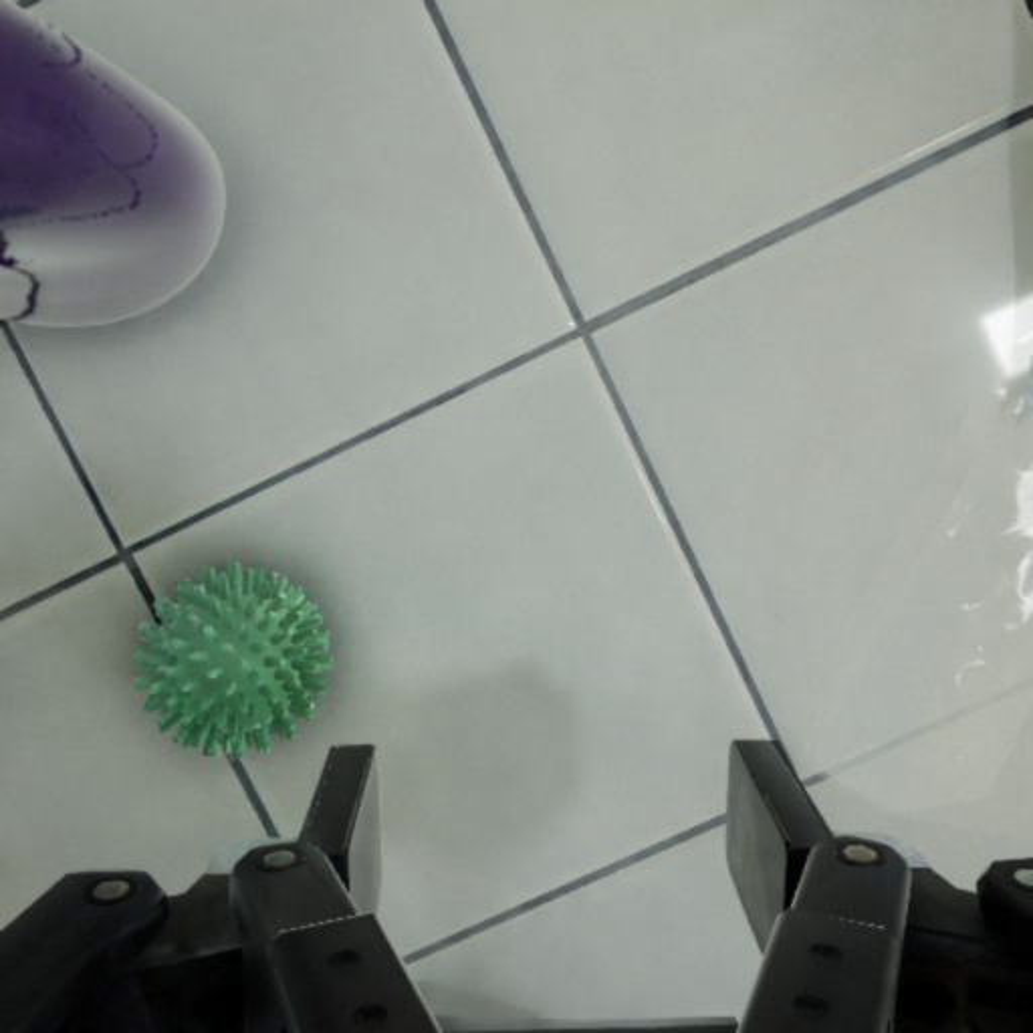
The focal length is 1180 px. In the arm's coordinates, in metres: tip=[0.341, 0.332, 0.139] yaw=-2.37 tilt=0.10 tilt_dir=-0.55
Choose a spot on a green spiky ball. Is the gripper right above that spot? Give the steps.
Green spiky ball: at (231, 662)
Going straight down, the gripper lands at: (555, 675)
Offset right in the image ≈ -0.063 m
Offset up in the image ≈ 0.010 m
Image right, in the arm's axes = (cos(yaw), sin(yaw)) = (cos(-2.37), sin(-2.37)) = (-0.717, -0.697)
Image up, in the arm's axes = (-sin(yaw), cos(yaw)) = (0.697, -0.717)
Move = offset right × image right + offset up × image up = -0.063 × (-0.717, -0.697) + 0.010 × (0.697, -0.717) = (0.052, 0.037) m
Target = tip + move = (0.341, 0.332) + (0.052, 0.037) = (0.393, 0.369) m
Distance to move = √(0.052² + 0.037²) = 0.064 m
Lined up (within 0.02 m)? 0.064 ≥ 0.02, so no
